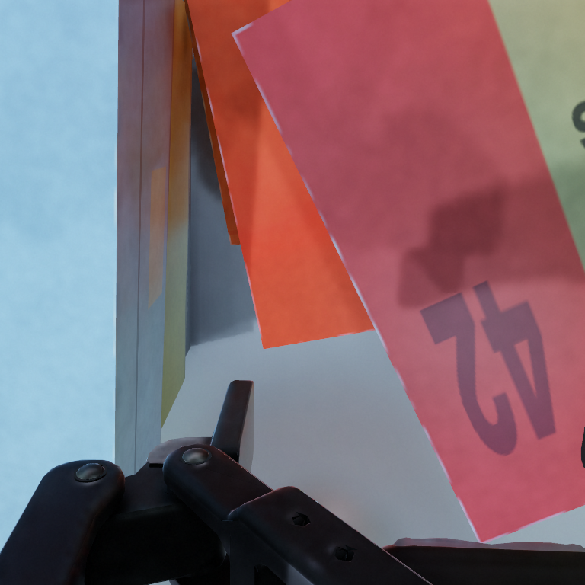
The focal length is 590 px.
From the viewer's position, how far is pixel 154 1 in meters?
0.28

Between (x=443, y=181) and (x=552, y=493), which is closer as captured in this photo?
(x=443, y=181)

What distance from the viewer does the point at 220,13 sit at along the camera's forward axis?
29.7 cm

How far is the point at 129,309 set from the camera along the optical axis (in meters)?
0.28

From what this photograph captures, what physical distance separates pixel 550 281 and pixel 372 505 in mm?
500

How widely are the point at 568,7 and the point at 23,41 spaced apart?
7.86 inches

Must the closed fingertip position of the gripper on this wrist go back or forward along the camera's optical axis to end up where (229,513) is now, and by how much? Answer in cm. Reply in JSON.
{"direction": "back", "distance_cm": 7.5}

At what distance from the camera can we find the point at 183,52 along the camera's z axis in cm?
40.1

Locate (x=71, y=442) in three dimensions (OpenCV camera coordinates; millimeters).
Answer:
(-106, 72, 281)

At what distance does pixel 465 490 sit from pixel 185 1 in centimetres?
34.7

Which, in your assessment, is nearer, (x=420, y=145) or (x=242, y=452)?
(x=242, y=452)

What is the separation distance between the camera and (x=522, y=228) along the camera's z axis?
21.0cm

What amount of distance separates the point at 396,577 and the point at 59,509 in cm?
5.4

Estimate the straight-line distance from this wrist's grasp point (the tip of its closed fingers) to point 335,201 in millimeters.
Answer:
77

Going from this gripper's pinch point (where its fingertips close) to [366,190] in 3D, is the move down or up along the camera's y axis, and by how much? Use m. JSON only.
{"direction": "up", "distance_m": 0.066}

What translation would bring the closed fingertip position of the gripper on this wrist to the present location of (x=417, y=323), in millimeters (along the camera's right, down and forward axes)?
(14, -18, 54)

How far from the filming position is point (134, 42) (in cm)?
25.2

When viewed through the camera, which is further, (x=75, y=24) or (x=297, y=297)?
(x=297, y=297)

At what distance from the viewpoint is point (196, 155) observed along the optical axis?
1.806 feet

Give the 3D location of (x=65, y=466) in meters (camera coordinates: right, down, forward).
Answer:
(-0.041, 0.031, 0.106)

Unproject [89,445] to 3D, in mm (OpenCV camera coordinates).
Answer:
(-97, 74, 282)

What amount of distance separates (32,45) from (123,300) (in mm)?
111

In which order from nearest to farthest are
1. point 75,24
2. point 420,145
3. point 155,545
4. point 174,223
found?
point 155,545
point 420,145
point 75,24
point 174,223

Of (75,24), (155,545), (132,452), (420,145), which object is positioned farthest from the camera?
(132,452)

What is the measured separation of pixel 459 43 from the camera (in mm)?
193

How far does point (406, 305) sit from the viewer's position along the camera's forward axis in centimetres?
21.9

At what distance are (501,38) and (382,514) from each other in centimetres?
57.1
